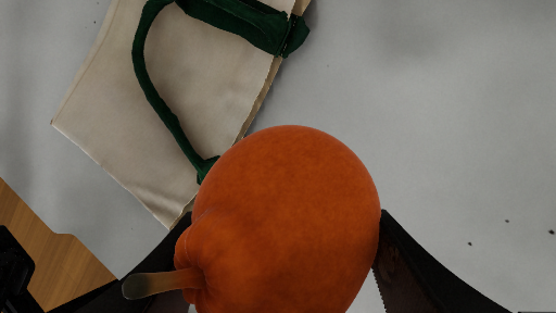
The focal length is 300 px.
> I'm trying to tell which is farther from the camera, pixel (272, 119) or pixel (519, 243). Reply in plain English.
As for pixel (272, 119) and pixel (519, 243), the farther away is pixel (272, 119).
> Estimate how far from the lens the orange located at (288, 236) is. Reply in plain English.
From the viewpoint of this photo, the orange located at (288, 236) is 9.4 centimetres away.
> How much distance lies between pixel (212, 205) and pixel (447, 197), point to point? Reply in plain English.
The straight-line distance between pixel (212, 205) and pixel (447, 197) is 23.9 centimetres.
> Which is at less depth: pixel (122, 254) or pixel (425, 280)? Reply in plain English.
Of pixel (122, 254) and pixel (425, 280), nearest the camera position is pixel (425, 280).
